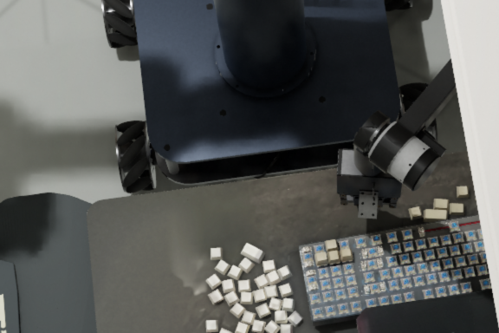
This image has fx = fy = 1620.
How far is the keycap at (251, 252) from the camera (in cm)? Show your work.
Actual span ~ 3.4 cm
Endpoints: (243, 248), (263, 258)
Apparent span = sqrt((263 - 243)**2 + (258 - 248)**2) = 22 px
Depth = focal length * actual span / apparent span = 1620 * 3.4 / 22 = 250.4 cm
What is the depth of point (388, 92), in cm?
304.1
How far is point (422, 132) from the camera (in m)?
2.13
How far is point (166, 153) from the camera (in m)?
3.02
